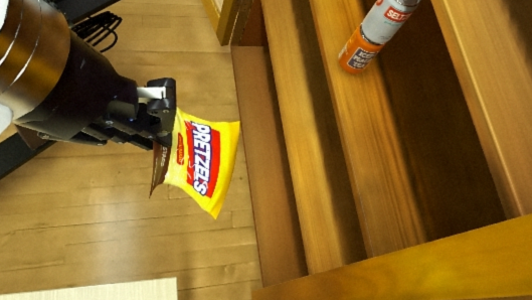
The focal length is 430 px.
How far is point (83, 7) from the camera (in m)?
0.801
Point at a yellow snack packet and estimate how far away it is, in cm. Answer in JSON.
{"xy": [199, 161], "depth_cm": 44.8}
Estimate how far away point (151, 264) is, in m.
1.344
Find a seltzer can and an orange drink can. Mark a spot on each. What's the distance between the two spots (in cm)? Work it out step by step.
Seltzer can: pixel (390, 7), depth ≈ 67.1 cm
Orange drink can: pixel (363, 48), depth ≈ 76.7 cm
Gap across the image ≈ 4.9 cm
Depth gap = 76.7 - 67.1 = 9.6 cm
Total distance = √(gap across the image² + depth gap²) = √(4.9² + 9.6²) = 10.8 cm
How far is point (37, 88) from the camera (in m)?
0.252
